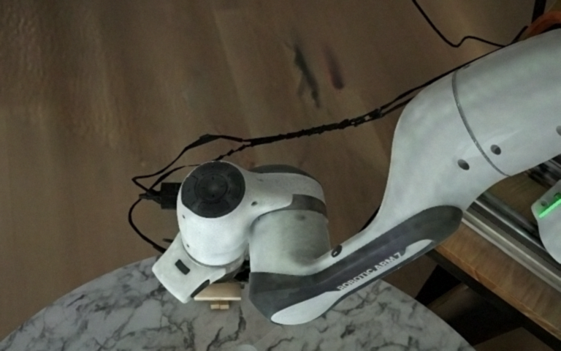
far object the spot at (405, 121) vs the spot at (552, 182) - The spot at (552, 182).
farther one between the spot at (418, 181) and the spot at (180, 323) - The spot at (180, 323).
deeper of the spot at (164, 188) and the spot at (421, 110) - The spot at (164, 188).
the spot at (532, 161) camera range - 46 cm.
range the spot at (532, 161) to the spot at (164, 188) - 49 cm.
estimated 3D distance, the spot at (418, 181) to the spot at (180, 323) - 56 cm.
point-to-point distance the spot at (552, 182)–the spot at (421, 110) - 73 cm.
